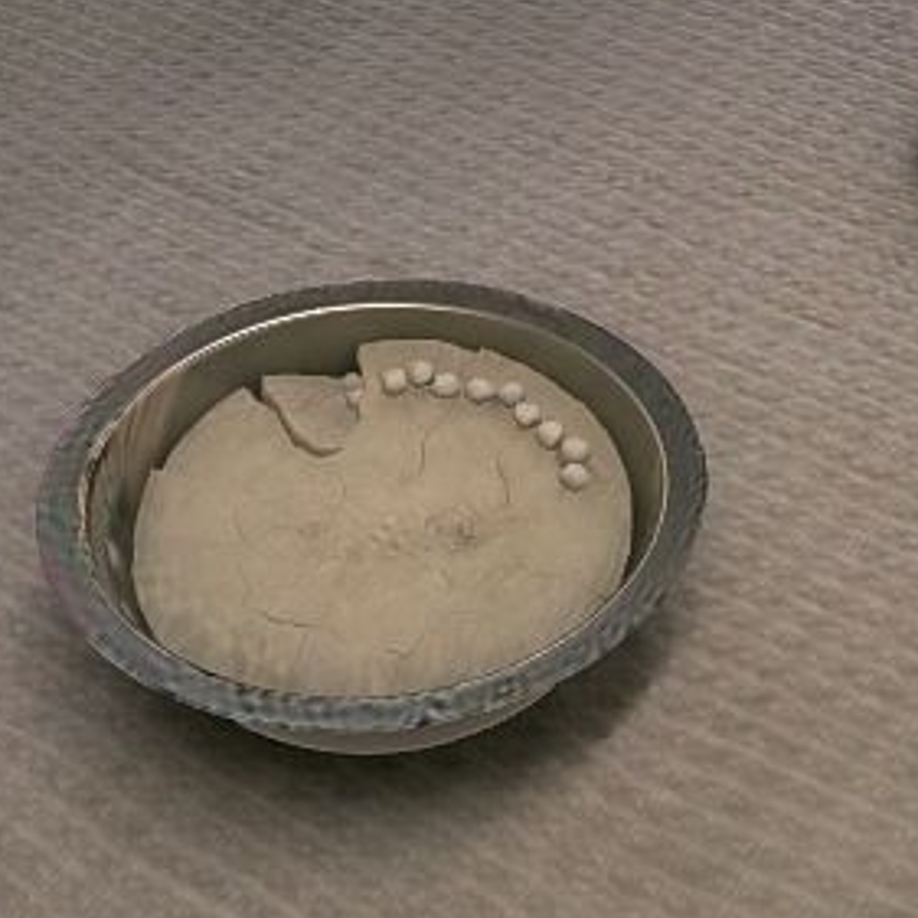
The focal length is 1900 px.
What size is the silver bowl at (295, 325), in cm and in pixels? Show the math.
Physical size ≈ 13.6 cm
Edges: (36, 516), (702, 516)
Size in the image = 702 - 36 = 666 px
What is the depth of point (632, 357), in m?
0.422
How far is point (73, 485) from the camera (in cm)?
39.6
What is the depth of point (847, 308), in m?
0.491
